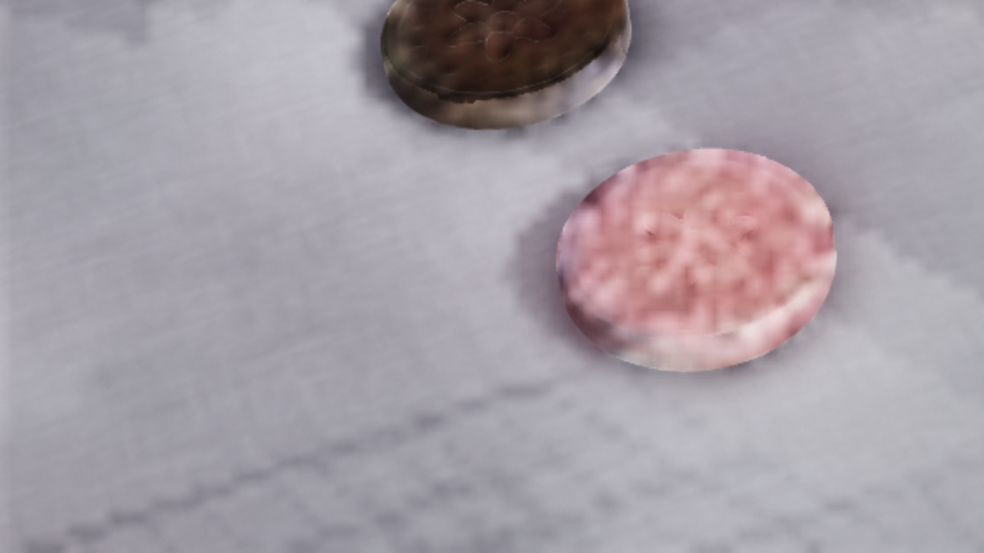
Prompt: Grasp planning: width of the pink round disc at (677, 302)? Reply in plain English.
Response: My estimate is 4.5 centimeters.

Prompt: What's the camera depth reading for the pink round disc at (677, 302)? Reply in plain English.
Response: Its depth is about 39.5 centimeters.

